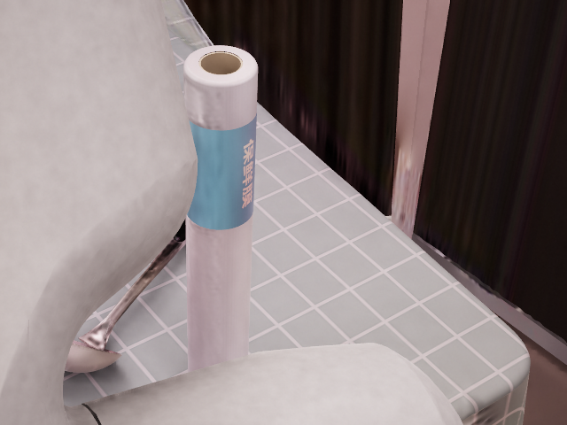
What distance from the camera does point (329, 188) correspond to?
3.586 feet

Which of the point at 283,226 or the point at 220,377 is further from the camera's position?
the point at 283,226

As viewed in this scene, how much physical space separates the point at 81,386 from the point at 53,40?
59.8 cm

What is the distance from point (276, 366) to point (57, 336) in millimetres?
87

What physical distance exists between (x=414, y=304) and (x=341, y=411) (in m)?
0.611

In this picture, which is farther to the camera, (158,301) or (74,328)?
(158,301)

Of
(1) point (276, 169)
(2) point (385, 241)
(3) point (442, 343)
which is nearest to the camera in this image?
(3) point (442, 343)

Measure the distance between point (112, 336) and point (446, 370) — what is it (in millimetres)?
270

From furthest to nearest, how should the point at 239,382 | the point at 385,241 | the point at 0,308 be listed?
the point at 385,241 > the point at 239,382 > the point at 0,308

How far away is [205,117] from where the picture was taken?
70.3 cm

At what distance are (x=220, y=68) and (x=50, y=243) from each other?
1.338 ft

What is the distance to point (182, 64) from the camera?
124.8cm

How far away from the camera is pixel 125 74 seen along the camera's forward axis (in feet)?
1.120

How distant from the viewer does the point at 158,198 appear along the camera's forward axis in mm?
346

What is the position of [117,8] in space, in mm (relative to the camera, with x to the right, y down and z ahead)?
(-49, -61, 343)

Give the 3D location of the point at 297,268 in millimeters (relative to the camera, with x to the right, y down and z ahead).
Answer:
(12, 49, 1004)

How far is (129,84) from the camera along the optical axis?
1.123 feet

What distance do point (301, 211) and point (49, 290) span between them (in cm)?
74.4

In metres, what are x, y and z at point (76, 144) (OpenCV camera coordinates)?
(-0.059, -0.019, 0.329)

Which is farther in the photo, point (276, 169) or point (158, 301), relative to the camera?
point (276, 169)

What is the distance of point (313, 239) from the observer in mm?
1035

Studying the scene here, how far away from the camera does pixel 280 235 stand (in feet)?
3.401

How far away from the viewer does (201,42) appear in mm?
1309
